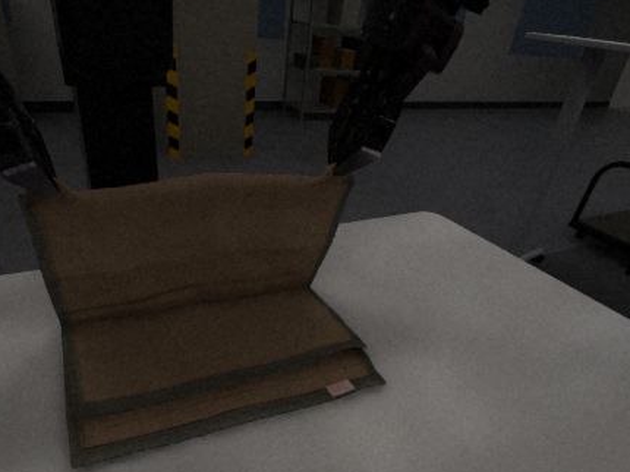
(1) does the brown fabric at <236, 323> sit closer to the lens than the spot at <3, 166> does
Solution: nope
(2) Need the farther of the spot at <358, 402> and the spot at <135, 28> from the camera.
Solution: the spot at <135, 28>
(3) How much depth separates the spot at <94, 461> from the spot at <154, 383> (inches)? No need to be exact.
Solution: 3 in
